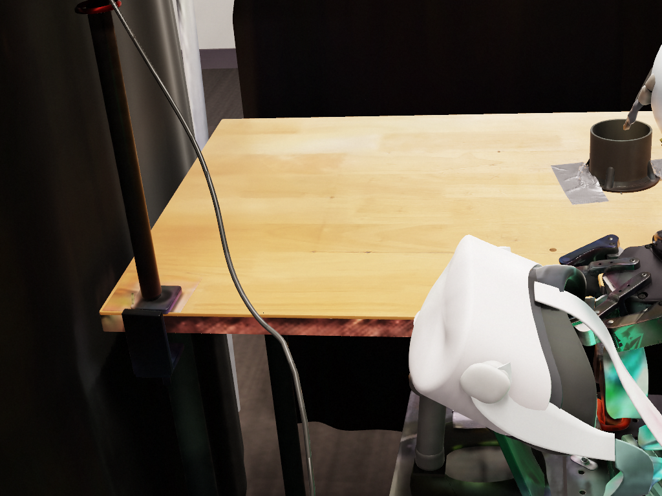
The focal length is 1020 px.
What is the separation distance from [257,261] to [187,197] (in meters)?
0.227

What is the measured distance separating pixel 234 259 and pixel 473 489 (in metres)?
0.489

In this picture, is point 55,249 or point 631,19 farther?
point 631,19

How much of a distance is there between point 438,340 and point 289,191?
68.9cm

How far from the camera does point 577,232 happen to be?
49.33 inches

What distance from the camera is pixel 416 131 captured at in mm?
1575

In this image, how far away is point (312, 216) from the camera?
4.426ft

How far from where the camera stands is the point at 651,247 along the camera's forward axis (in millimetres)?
892

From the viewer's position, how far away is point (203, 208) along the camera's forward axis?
1.395 m

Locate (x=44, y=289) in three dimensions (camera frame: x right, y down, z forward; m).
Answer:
(-0.322, 0.047, 1.143)

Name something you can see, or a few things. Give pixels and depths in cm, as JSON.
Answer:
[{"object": "white vr headset", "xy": [521, 341], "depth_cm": 72.8}]

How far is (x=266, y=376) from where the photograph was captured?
2.512 metres

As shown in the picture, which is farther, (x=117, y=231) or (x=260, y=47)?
(x=260, y=47)

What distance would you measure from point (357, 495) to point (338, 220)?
0.960 metres

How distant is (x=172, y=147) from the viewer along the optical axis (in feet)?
5.174

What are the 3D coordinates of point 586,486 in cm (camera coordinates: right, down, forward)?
(21.7, 20.3, 86.6)

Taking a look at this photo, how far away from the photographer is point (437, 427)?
2.892 feet

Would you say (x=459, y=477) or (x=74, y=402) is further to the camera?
(x=74, y=402)
